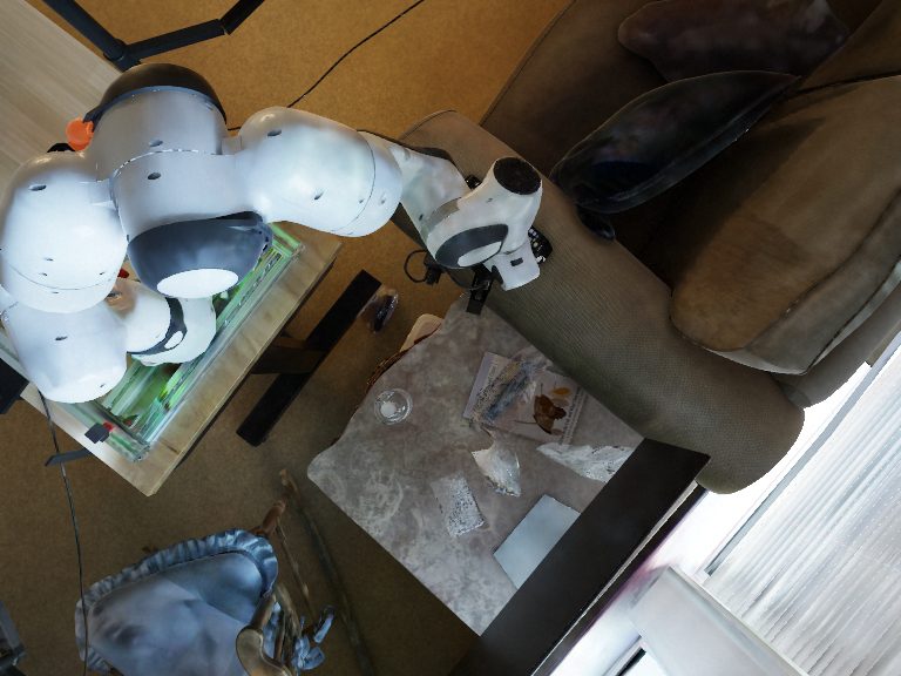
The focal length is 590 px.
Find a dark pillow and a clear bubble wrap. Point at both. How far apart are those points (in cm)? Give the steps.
Dark pillow: at (602, 168), depth ≈ 110.6 cm
Clear bubble wrap: at (463, 518), depth ≈ 124.4 cm
Difference across the image ≈ 74.6 cm
Depth difference = 124.4 - 110.6 = 13.8 cm
Total distance = sqrt(difference across the image^2 + depth difference^2) = sqrt(74.6^2 + 13.8^2) = 75.9 cm
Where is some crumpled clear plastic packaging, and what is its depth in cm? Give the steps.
Pixel: (498, 406)
Edge pixels: (490, 381), (530, 405)
Apparent size = sqrt((530 - 490)^2 + (405 - 381)^2) = 47 px
Real size ≈ 9.9 cm
Distance from the camera = focal length * real size / apparent size = 590 * 9.9 / 47 = 124.3 cm
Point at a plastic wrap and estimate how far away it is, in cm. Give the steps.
Pixel: (495, 468)
Edge pixels: (491, 447), (510, 495)
Apparent size = sqrt((510 - 491)^2 + (495 - 447)^2) = 52 px
Real size ≈ 10.8 cm
Distance from the camera = focal length * real size / apparent size = 590 * 10.8 / 52 = 122.5 cm
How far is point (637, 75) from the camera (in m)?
1.437
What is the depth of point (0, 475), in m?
1.824
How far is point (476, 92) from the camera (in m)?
1.871
